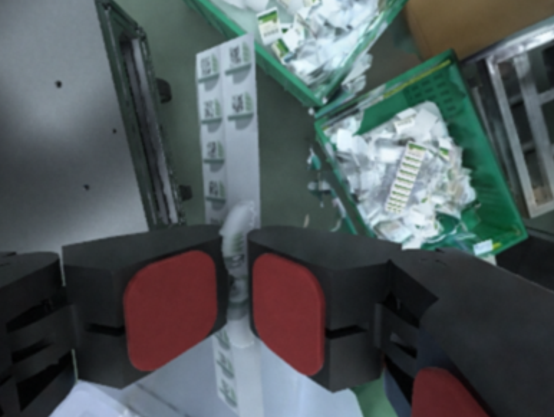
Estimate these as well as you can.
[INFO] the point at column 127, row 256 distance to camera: 7.7 centimeters
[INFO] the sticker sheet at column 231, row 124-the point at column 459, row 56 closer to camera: the sticker sheet at column 231, row 124
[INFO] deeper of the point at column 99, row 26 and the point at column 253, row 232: the point at column 99, row 26
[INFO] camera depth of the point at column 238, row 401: 14.2 centimeters
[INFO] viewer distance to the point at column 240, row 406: 14.2 centimeters
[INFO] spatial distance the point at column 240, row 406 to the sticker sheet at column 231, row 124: 14.9 centimeters
